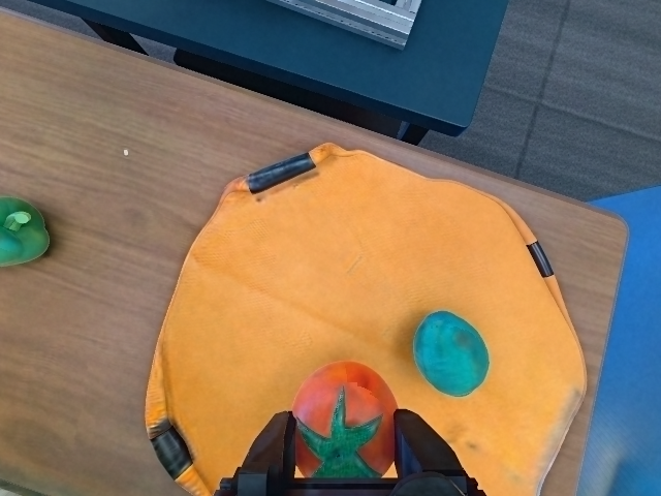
Identify whichever of the red tomato at (329, 413) and pixel (362, 216) lies farther from the camera. Answer: The farther one is pixel (362, 216).
What's the range from the camera to pixel (216, 321)? Give it in cm. Answer: Somewhere near 21.4 cm.
How far does pixel (512, 100) lie from the point of view of this shot? Give it in cm. Answer: Looks like 100.5 cm.
the depth at pixel (627, 94)? Give it in cm. Answer: Roughly 100.6 cm.
depth check: pixel (77, 432) vs pixel (581, 197), which is farther Answer: Pixel (581, 197) is farther.
In this picture, how far from the camera is pixel (24, 45)? Give it in cm. Answer: 22.6 cm, roughly.
